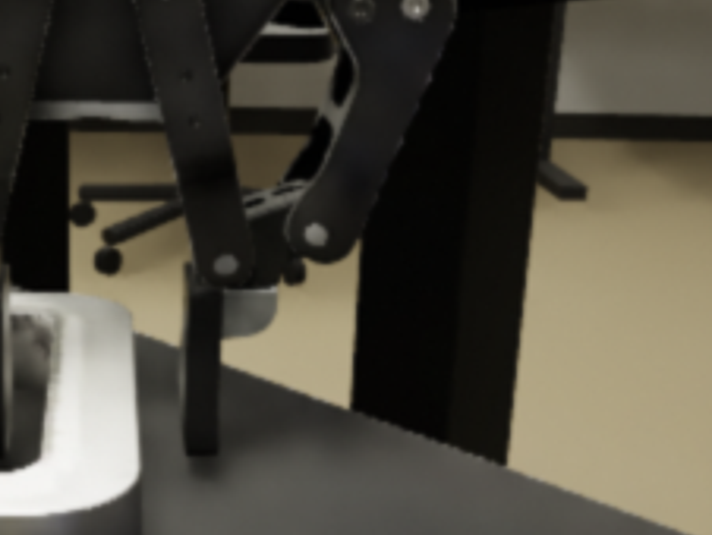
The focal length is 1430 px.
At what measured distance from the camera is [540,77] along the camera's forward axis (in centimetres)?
77.5

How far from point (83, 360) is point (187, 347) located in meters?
0.036

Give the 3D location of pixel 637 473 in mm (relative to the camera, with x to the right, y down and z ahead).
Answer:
(400, 293, 2038)

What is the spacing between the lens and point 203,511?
0.954 ft

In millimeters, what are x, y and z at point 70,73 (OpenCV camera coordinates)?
(-54, -37, 271)

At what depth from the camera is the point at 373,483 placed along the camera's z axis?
12.18 inches

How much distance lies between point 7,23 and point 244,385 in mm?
129

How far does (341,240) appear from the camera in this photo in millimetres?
287

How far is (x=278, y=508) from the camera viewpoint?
294 millimetres

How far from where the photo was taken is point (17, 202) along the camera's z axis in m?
1.023

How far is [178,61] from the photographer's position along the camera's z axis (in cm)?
26.8

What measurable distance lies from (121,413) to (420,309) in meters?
0.498

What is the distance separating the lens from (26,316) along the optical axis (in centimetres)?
34.3

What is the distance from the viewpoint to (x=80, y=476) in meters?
0.258

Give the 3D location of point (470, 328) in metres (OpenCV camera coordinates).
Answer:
(0.062, 0.034, 0.780)
